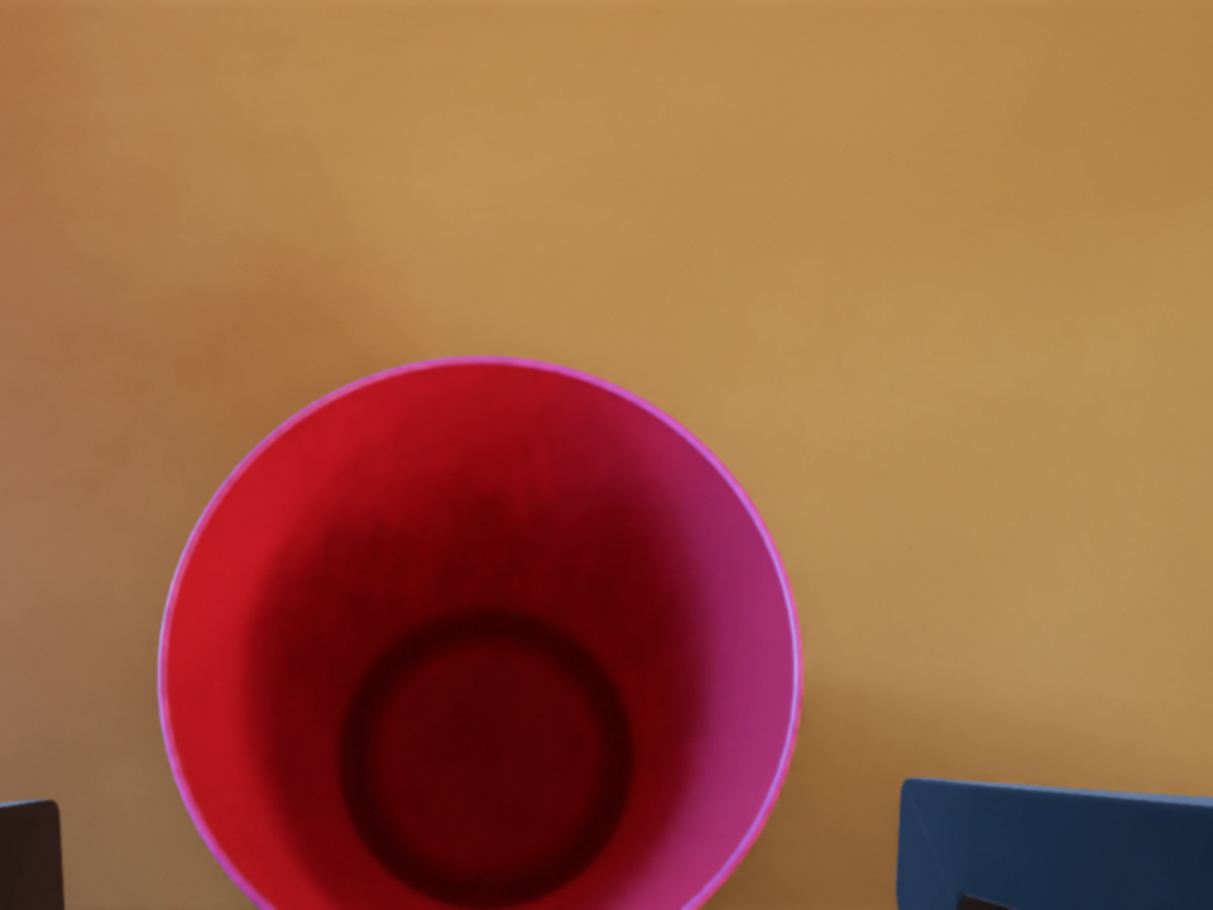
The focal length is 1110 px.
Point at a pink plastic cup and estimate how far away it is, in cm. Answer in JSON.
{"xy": [566, 590], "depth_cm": 20.4}
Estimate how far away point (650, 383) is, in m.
0.246
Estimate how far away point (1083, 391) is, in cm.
24.4
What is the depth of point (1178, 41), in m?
0.286
